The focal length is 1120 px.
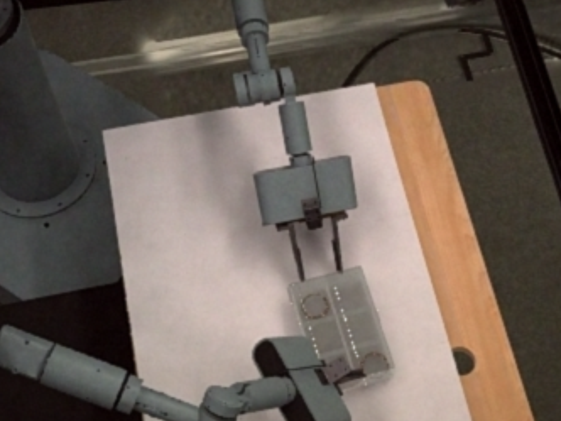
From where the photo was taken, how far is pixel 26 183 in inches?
90.83

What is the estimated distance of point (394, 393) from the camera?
1.756 meters

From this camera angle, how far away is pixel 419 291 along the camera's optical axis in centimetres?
183.8

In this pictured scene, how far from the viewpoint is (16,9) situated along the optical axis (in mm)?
2005

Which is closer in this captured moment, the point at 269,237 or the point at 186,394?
the point at 186,394

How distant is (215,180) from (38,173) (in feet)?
1.653

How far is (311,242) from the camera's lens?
1888 mm

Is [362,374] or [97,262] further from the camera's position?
[97,262]

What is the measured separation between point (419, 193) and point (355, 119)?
0.181 meters

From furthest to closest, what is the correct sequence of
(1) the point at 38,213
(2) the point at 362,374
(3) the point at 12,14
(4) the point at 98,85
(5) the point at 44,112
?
(4) the point at 98,85 > (1) the point at 38,213 > (5) the point at 44,112 > (3) the point at 12,14 > (2) the point at 362,374

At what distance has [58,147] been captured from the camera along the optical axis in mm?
2277

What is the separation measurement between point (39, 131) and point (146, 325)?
0.557m

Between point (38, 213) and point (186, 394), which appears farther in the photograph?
point (38, 213)

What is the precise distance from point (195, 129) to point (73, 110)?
584mm

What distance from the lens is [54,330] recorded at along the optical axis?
2.022 m

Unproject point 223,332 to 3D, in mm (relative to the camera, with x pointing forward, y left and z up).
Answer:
(1815, 91, -196)

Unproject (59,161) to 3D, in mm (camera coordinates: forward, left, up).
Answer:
(2306, 450, 100)

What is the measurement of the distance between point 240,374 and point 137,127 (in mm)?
503

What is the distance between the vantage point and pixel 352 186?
179.5 cm

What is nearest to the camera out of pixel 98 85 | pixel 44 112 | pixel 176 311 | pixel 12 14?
pixel 176 311

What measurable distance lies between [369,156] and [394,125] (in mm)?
93

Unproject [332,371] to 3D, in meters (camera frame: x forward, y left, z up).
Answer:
(1.593, -0.073, -0.228)

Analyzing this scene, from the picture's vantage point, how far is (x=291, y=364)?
1.557m
